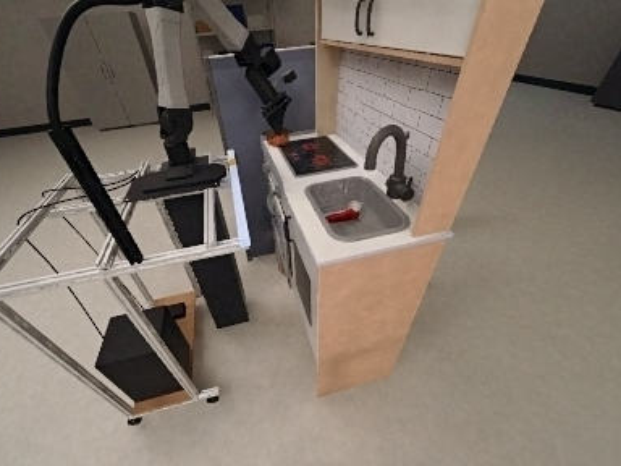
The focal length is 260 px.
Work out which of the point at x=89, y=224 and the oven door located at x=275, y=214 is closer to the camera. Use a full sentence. Looking at the point at x=89, y=224 and the oven door located at x=275, y=214, what sits nearer the lens is the oven door located at x=275, y=214.
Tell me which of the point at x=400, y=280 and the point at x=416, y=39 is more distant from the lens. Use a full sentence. Given the point at x=400, y=280 and the point at x=416, y=39, the farther one from the lens is the point at x=400, y=280.
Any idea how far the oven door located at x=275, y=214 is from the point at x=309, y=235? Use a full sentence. A straight line from the oven door located at x=275, y=214 to the point at x=309, y=235 would be 34.3 cm long.
